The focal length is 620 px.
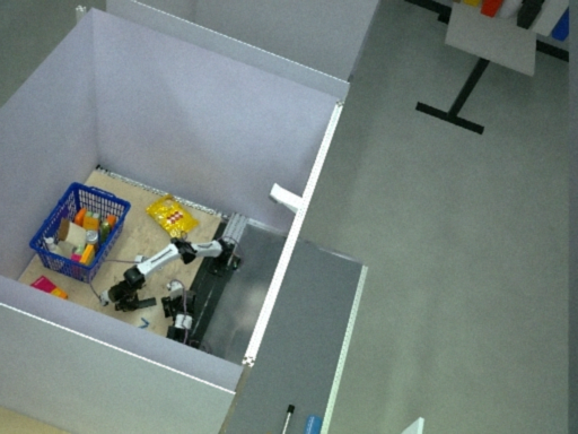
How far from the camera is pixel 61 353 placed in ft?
5.933

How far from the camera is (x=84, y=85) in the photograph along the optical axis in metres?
2.687

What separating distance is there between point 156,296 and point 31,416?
2.350 feet

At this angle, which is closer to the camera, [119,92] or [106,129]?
[119,92]

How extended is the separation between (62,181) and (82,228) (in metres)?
0.240

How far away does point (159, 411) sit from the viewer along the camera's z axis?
194.5 centimetres

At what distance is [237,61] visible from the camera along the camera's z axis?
248.5 centimetres

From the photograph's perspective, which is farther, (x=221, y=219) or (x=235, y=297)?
(x=221, y=219)

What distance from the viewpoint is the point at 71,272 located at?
2754 millimetres

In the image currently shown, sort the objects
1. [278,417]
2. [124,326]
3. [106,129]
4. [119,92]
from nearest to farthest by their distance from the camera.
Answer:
[124,326] → [278,417] → [119,92] → [106,129]

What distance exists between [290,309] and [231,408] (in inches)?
38.24

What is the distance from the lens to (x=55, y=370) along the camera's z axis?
1.931 metres

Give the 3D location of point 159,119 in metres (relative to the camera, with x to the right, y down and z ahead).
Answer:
(-0.597, -0.451, 2.861)

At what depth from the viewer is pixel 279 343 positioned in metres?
2.834

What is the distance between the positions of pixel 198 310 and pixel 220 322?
120 millimetres

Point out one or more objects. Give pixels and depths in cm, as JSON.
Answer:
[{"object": "yellow bag", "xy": [178, 222], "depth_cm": 306.6}, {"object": "blue shopping basket", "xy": [77, 185], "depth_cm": 286.3}]

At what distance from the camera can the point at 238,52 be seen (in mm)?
2576

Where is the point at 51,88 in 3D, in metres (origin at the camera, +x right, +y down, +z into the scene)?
(-0.919, -0.496, 2.395)
